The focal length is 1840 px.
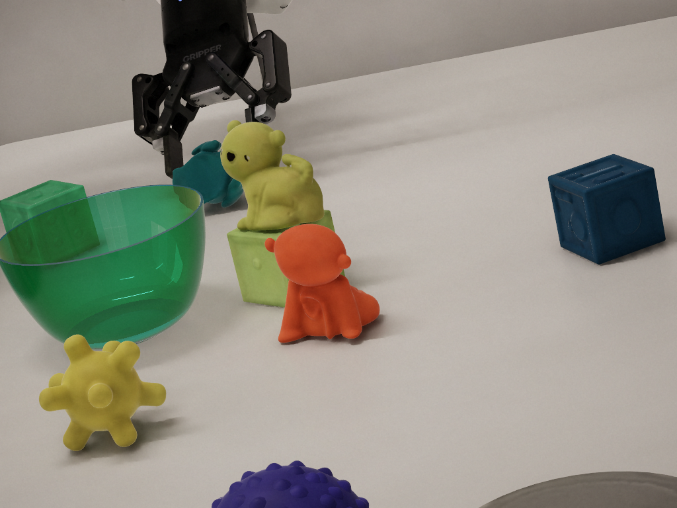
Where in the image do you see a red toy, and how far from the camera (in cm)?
[311,288], 121.0 cm

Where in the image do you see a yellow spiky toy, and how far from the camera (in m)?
(115, 393), 1.114 m

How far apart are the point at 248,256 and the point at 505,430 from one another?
1.067 ft

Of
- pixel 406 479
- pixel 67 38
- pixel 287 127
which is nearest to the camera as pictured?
pixel 406 479

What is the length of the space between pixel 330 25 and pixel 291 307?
27.76 inches

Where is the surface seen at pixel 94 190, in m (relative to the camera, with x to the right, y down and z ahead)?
(-0.225, -0.059, 1.697)

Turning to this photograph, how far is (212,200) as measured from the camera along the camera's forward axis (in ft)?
5.046

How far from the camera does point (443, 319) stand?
121.0 centimetres

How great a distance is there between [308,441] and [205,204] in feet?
1.738

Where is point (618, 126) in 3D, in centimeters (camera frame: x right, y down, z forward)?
(23.3, -10.6, 152.9)

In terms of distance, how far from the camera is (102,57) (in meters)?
1.907

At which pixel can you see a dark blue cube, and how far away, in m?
(622, 209), 1.235 m

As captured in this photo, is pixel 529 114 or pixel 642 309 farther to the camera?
pixel 529 114

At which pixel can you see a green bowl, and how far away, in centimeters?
(146, 281), 124.2 centimeters

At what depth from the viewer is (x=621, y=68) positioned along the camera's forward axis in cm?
169.6

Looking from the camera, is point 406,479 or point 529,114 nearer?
point 406,479

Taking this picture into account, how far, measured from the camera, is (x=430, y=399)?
1095 millimetres

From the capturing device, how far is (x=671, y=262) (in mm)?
1216

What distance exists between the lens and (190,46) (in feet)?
5.227

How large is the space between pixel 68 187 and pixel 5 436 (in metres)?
0.375

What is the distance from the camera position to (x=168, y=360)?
125.0 centimetres
